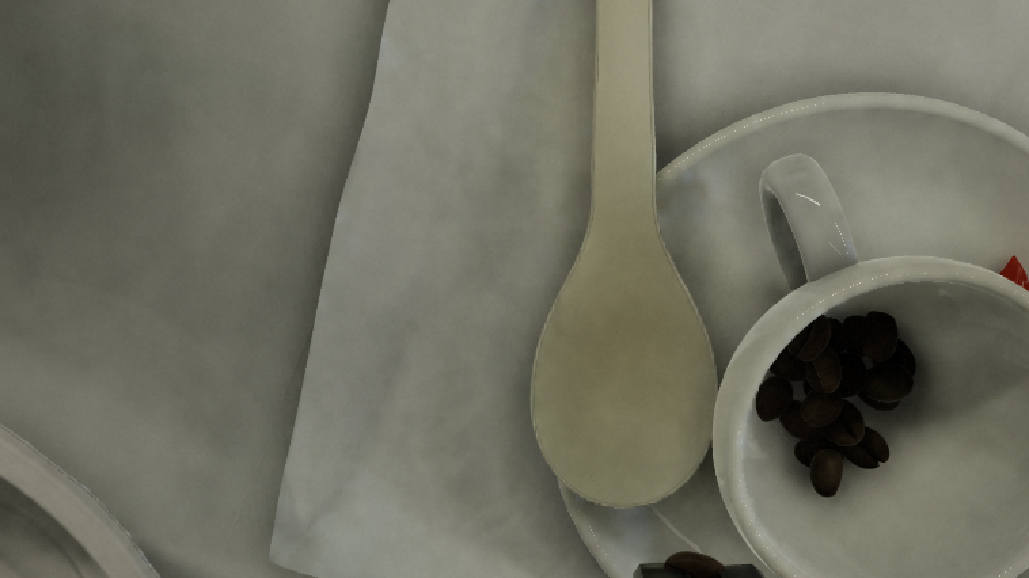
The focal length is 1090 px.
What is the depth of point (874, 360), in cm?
22.0
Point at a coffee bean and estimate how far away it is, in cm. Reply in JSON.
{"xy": [877, 337], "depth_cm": 21.7}
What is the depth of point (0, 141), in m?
0.23
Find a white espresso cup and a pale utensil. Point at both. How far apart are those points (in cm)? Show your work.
White espresso cup: pixel (982, 485), depth ≈ 20.9 cm
Pale utensil: pixel (648, 383), depth ≈ 21.8 cm
Gap in the image plane ≈ 6.5 cm
Depth gap = 21.8 - 20.9 = 0.9 cm
Distance = sqrt(gap in the image plane^2 + depth gap^2) = sqrt(6.5^2 + 0.9^2) = 6.6 cm
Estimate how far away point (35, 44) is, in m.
0.23
